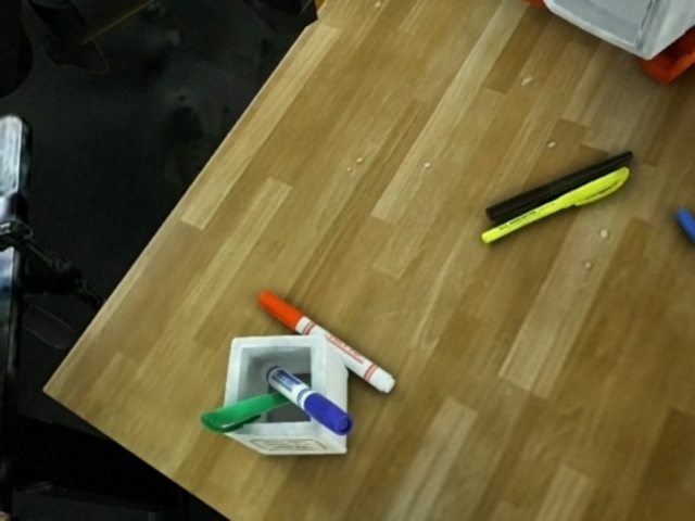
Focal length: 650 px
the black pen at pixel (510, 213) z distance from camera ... 557 millimeters
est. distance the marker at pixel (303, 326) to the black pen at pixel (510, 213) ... 201 millimeters
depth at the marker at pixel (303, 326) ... 538 millimeters
